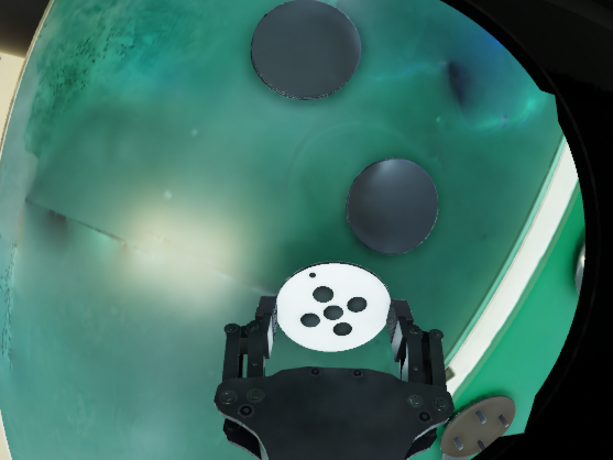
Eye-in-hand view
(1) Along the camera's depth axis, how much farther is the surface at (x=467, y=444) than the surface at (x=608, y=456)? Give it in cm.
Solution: Estimated 25.9 cm.
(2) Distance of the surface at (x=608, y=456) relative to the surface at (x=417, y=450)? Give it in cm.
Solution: It comes to 12.6 cm.
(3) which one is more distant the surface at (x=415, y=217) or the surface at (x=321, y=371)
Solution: The surface at (x=415, y=217) is further.
